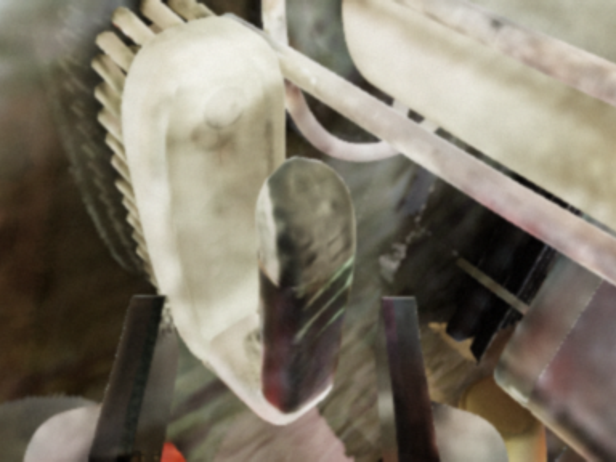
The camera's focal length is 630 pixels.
> What depth does the camera see pixel 546,295 at?
0.294 m.
> Which would the camera see as farther away: the scrub brush at 239,273 or pixel 462,345?
Pixel 462,345.
> For my depth test, please say which of pixel 461,185 and pixel 398,255 is the farther object.
Pixel 398,255.
> i need the depth for pixel 172,56
0.118 m.
> what is distance of pixel 93,457 to the camera
0.104 m.
> 0.42 m — is pixel 379,271 closer than that to the camera?
Yes.
> How far is the scrub brush at 239,273 to pixel 461,185?
0.081 m.
> Using depth, how far is pixel 462,345 from pixel 93,457?
0.342 m.
